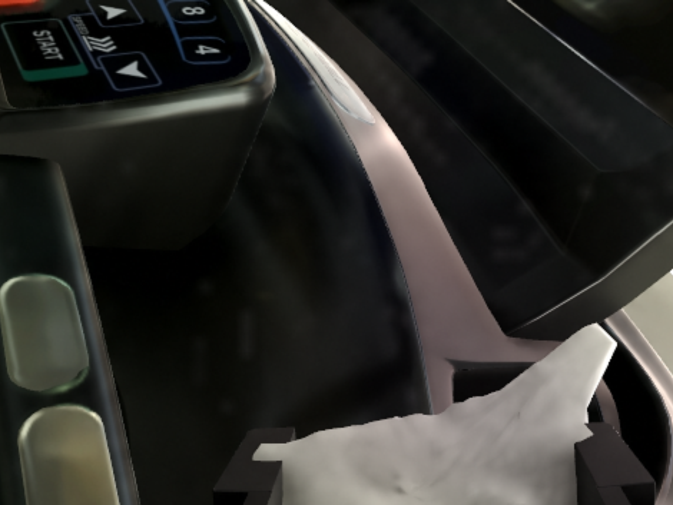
How far left or right should I steer the arm to line up with the black treadmill crossbar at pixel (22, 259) (millimetres)? Positive means right. -146
What's the range from the camera to the black treadmill crossbar (millimetres)? 253
In the wrist image, what vertical offset does the black treadmill crossbar have from the end effector's pointing axis (millimetres)? Positive means up. 6
